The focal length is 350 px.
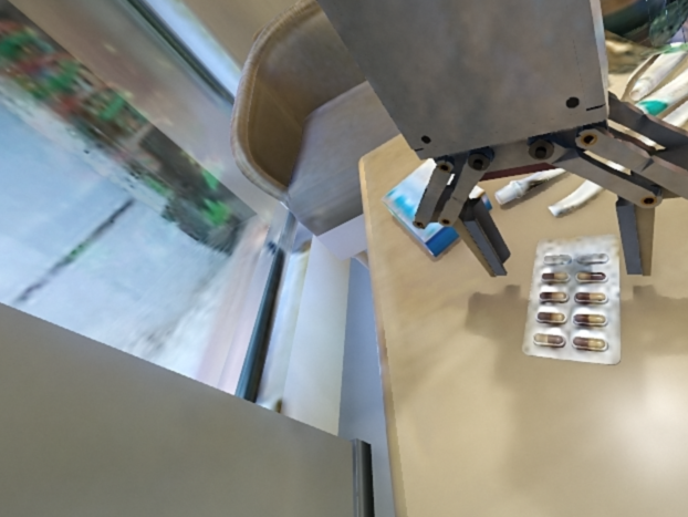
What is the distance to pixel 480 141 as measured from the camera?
13.5cm

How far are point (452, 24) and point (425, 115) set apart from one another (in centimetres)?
3.8

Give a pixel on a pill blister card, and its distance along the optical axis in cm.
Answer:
(574, 312), 21.3 cm

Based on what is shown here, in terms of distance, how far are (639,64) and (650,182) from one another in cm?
29.3

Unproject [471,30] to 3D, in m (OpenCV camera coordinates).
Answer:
(0.042, -0.074, 0.102)

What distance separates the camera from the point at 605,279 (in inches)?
8.18

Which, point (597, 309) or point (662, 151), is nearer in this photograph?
point (662, 151)

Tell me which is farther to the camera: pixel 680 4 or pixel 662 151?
pixel 680 4

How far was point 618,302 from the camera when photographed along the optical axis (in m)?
0.20

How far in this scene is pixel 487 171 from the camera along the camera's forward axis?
6.20 inches

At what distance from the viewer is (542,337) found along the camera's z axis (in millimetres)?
215

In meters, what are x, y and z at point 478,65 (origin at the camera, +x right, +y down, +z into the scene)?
(0.048, -0.067, 0.110)

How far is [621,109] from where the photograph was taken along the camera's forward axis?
0.403 ft

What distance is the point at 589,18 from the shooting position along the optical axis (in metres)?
0.08

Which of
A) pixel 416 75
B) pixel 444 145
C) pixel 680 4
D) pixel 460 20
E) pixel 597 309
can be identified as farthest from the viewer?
pixel 680 4

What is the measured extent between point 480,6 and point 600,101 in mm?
51

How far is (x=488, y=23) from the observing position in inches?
3.84

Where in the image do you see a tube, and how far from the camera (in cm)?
(657, 72), 26.1 cm

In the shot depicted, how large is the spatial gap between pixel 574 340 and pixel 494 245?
0.08 m
